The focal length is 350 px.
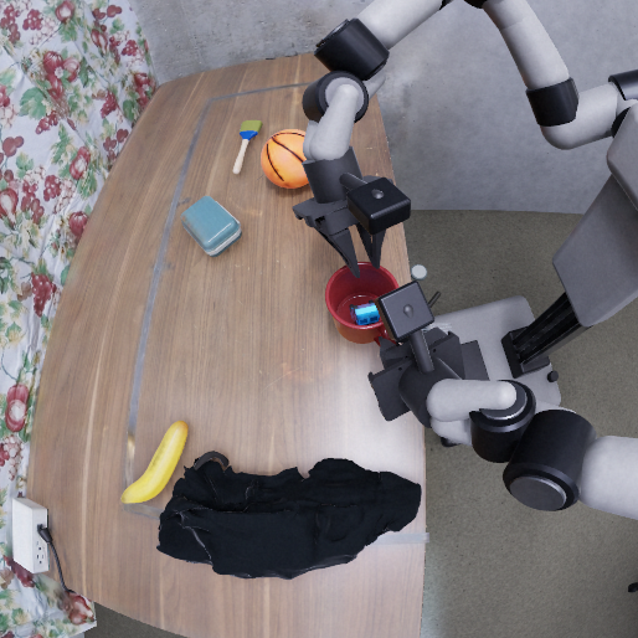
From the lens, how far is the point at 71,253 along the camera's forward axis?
0.678 metres

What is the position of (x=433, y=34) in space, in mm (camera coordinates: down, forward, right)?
(-897, 792, 379)

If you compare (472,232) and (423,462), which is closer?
(423,462)

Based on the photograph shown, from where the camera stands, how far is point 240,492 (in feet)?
1.360

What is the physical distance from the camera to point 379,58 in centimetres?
26.9

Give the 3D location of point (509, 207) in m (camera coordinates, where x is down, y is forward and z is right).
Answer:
(-0.564, 1.563, 1.010)

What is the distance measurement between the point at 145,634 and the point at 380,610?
1.509 m

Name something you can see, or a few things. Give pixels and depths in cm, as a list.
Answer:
- teal case [205, 222]: 58.3 cm
- white power strip [27, 536]: 38.7 cm
- yellow banana [160, 459]: 44.9 cm

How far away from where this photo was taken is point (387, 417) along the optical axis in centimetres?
35.4

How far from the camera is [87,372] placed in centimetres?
55.2

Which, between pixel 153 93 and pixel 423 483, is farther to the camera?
pixel 153 93

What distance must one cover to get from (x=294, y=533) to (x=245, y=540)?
6.6 cm

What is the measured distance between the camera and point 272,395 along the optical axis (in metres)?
0.506

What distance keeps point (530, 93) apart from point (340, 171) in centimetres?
36.4

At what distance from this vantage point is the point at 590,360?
1.248 metres

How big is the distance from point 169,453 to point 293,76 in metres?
1.001

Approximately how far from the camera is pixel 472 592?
97.6 cm

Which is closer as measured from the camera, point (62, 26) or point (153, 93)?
point (62, 26)
